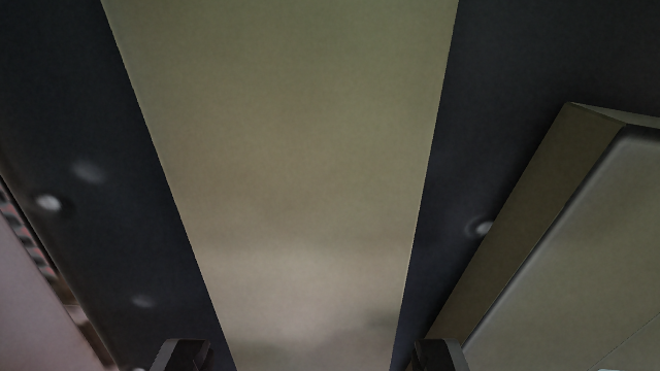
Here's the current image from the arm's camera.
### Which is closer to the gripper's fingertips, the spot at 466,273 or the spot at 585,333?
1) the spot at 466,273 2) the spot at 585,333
1

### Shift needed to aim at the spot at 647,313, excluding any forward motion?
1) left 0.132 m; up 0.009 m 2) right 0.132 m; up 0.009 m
2

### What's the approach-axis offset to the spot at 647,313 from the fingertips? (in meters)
0.007 m

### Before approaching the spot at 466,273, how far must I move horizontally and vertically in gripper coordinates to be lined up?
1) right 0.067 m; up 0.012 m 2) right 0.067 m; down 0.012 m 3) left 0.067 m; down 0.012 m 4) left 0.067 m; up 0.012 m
1

